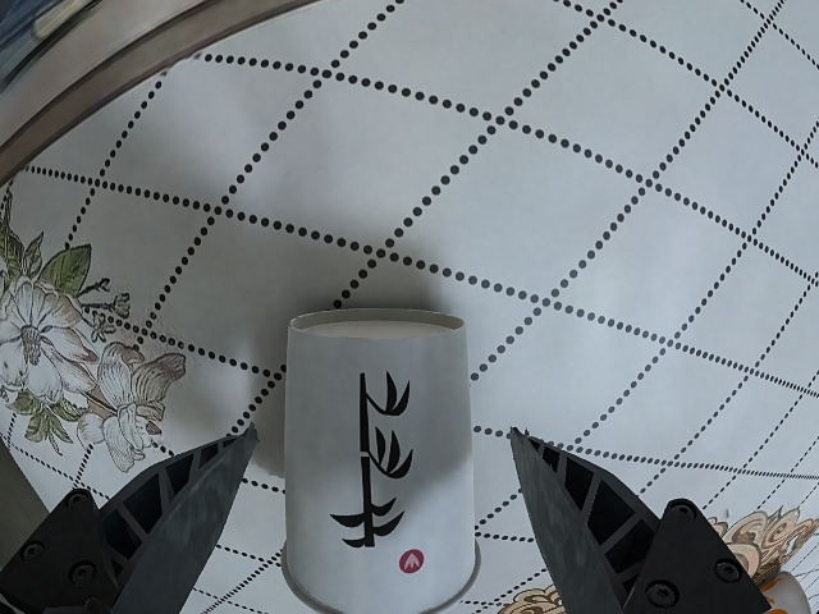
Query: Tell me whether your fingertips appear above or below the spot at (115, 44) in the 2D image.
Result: below
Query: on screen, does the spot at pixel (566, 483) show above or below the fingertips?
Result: below
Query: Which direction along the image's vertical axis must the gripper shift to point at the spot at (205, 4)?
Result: up
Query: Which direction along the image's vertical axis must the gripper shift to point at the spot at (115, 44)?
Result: up
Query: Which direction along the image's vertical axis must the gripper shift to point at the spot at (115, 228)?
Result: up
